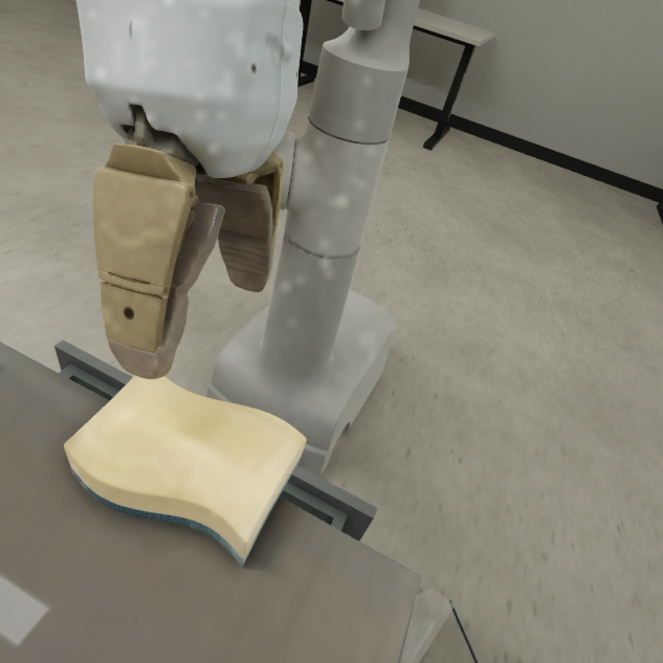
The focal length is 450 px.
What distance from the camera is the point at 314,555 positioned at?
24.4cm

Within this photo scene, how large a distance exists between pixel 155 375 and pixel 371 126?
1.960 feet

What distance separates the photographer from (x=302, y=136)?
2.463ft

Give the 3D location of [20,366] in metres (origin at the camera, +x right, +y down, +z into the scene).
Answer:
(-0.202, 0.022, 0.290)

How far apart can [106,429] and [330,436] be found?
0.881 m

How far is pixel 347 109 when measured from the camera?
2.181ft

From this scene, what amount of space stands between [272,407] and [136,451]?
87.1cm

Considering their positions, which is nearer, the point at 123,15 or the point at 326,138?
the point at 123,15

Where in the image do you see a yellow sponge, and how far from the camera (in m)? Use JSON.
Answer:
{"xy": [177, 479], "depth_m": 0.227}

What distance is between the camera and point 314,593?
0.230 metres

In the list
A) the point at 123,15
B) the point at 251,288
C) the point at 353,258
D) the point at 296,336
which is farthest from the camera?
the point at 296,336

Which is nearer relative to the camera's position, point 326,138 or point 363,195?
point 326,138

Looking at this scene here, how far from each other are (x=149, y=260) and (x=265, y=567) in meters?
0.166

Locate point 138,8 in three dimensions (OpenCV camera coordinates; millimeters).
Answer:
(-68, -113, 157)

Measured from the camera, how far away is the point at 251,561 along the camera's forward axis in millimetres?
235

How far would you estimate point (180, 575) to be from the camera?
8.78 inches

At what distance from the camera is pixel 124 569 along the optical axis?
22.0cm

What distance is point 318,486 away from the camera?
67.3 centimetres
